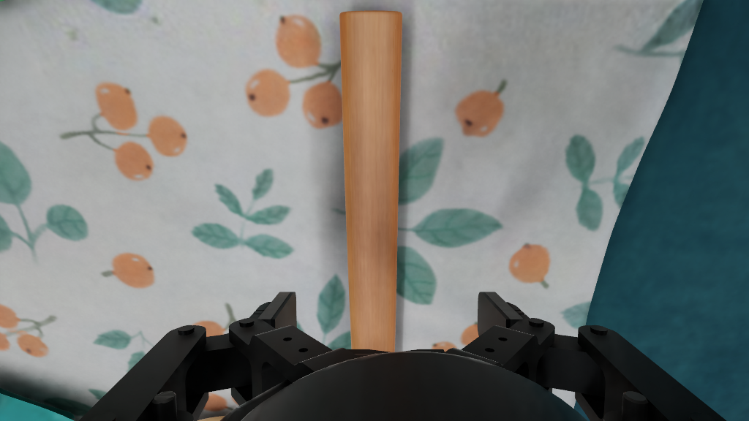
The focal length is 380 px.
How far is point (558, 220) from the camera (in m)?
0.214
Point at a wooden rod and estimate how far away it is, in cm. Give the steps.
Pixel: (374, 207)
Opposite edges: (344, 181), (398, 181)
Span in the image = 398 - 344 = 54 px
True span ≈ 2.6 cm
Distance = focal length * true span / span in the image = 380 * 2.6 / 54 = 18.3 cm
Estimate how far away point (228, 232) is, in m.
0.216
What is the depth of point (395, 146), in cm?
17.4
